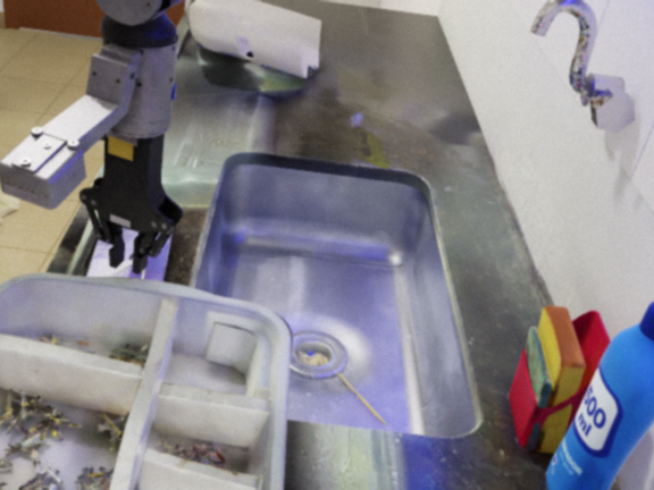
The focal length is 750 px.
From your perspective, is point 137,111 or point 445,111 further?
point 445,111

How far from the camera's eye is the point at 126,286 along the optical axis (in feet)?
2.27

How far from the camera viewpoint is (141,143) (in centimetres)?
60.8

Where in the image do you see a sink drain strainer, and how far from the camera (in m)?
(328,352), 0.995 m

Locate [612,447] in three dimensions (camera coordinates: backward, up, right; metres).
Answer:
(-0.584, -0.154, 0.217)

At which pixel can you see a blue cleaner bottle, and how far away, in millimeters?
(640, 369), 550 millimeters

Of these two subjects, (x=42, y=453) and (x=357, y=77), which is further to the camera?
(x=357, y=77)

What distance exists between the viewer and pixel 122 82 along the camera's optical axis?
54.0 centimetres

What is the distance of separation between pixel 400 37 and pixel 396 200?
2.104ft

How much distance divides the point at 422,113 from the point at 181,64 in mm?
445

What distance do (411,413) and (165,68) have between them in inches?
20.74

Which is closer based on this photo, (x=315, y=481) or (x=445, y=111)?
(x=315, y=481)

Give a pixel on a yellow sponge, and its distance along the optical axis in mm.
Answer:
(560, 372), 639 mm

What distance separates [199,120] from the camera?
1173mm

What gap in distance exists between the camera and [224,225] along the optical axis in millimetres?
1128

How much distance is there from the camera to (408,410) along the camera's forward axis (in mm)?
914

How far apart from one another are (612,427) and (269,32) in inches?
41.19

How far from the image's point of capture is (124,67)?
53.7cm

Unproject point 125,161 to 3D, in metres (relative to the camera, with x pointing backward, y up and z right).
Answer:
(-0.622, 0.070, -0.168)

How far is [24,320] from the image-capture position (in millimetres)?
681
